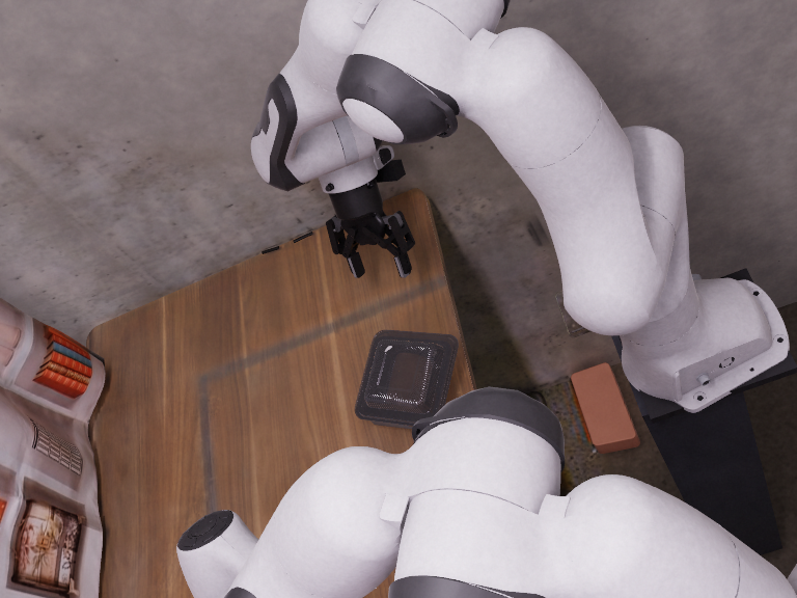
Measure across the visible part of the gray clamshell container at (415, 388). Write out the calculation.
True span ≈ 15.3 cm
Opposite edges: (394, 426), (417, 332)
Apparent span = √((417 − 394)² + (426 − 332)²) = 97 px
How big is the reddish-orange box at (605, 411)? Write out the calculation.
True span ≈ 21.2 cm
Opposite edges: (591, 367), (618, 450)
Apparent span = √((618 − 591)² + (450 − 367)²) = 87 px
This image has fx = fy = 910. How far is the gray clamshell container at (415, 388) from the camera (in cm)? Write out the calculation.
Distance = focal length × true span / apparent span = 910 × 15.3 / 97 = 143.5 cm
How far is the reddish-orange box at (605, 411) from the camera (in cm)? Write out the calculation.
Distance = focal length × true span / apparent span = 910 × 21.2 / 87 = 221.7 cm
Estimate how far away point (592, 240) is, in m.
0.937
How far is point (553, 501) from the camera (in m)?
0.645
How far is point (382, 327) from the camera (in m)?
1.531
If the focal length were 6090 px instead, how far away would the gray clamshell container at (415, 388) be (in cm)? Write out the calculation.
Distance = focal length × true span / apparent span = 6090 × 15.3 / 97 = 960.6 cm
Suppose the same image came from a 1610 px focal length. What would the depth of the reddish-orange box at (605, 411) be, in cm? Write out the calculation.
Distance = focal length × true span / apparent span = 1610 × 21.2 / 87 = 392.3 cm
